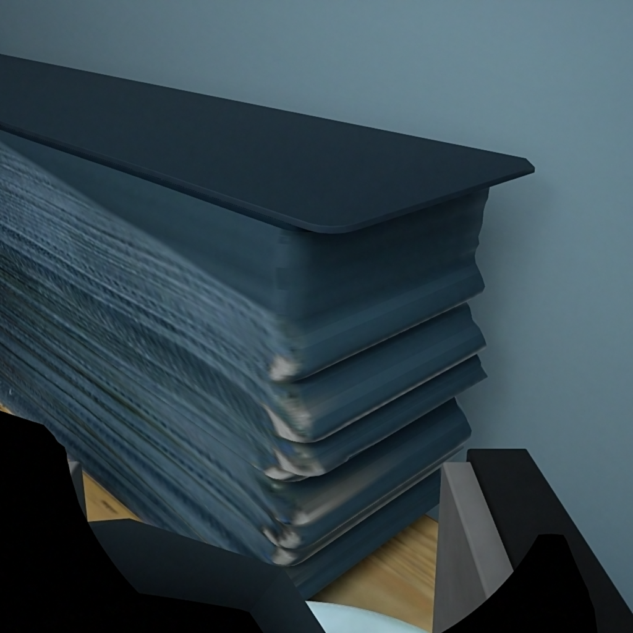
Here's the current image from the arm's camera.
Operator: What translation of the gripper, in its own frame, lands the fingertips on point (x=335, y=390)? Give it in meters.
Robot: 0.012 m to the right / 0.040 m down / 0.142 m forward
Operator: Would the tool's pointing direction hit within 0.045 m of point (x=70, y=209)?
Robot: no
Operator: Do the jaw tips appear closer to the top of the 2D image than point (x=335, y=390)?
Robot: no
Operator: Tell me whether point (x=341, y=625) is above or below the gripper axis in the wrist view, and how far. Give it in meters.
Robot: 0.049 m down
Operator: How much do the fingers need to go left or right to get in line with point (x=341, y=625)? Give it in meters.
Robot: 0.011 m to the right
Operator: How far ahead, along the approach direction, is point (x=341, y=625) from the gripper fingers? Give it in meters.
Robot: approximately 0.048 m
